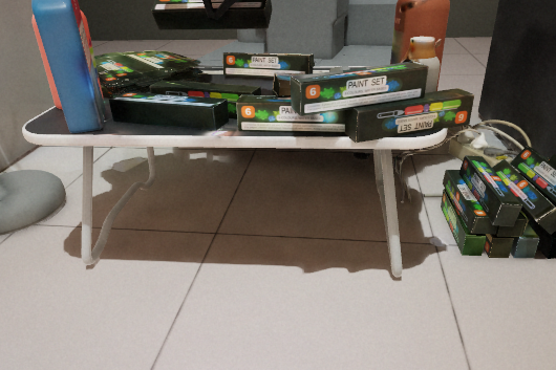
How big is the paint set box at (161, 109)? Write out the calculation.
Physical size ≈ 18.0 cm
Endpoints: (110, 106), (228, 115)
Apparent size = √((228 - 110)² + (115 - 106)²) = 118 px
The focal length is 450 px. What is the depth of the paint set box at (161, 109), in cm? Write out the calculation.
Distance from the camera = focal length · physical size / apparent size = 450 · 18.0 / 118 = 68.6 cm
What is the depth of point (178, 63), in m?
0.857
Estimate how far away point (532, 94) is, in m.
1.038
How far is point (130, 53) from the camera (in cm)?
94.7
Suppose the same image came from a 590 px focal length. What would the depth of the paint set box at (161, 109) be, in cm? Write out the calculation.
Distance from the camera = focal length · physical size / apparent size = 590 · 18.0 / 118 = 90.0 cm
